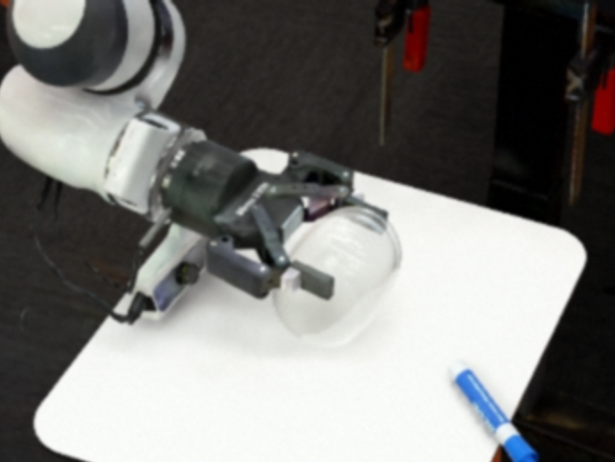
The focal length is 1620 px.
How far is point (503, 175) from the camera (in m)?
1.786
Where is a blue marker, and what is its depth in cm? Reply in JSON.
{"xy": [482, 409], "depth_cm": 128.4}
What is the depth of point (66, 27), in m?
1.252
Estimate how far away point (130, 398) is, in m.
1.328
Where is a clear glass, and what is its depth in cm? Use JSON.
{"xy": [358, 274], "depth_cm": 126.7}
